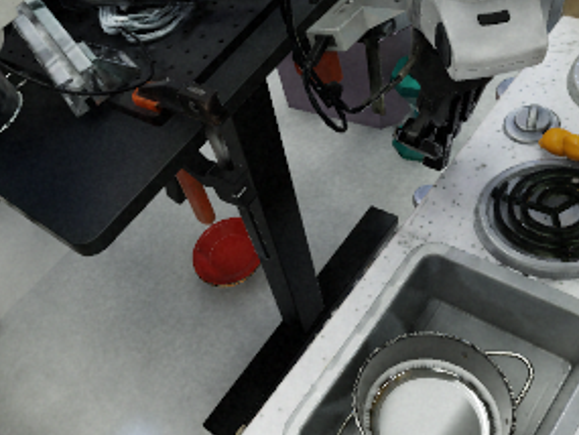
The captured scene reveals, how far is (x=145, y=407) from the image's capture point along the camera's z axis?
1124 millimetres

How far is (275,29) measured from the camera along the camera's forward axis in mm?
608

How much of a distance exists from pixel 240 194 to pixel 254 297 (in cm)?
69.9

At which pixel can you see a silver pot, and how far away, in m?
[429, 425], 0.537 m

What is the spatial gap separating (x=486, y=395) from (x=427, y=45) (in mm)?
312

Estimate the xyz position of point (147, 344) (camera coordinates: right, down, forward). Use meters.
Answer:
(-0.314, 0.279, 1.216)

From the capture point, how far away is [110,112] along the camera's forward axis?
1.897 ft

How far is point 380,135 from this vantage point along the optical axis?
1.476 m

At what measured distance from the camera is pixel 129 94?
22.44 inches

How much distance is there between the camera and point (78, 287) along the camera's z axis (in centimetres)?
134.7

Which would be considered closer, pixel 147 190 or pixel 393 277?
pixel 147 190

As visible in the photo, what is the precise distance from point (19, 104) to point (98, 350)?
2.475 ft

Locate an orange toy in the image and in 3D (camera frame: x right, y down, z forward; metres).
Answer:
[575, 145], at (0.265, -0.065, 0.585)

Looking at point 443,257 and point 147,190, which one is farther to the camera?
point 443,257

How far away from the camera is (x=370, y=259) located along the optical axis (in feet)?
4.058

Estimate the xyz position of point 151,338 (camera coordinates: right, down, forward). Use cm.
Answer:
(-30.6, 26.7, 122.4)

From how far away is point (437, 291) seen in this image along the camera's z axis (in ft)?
1.996

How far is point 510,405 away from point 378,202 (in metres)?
0.886
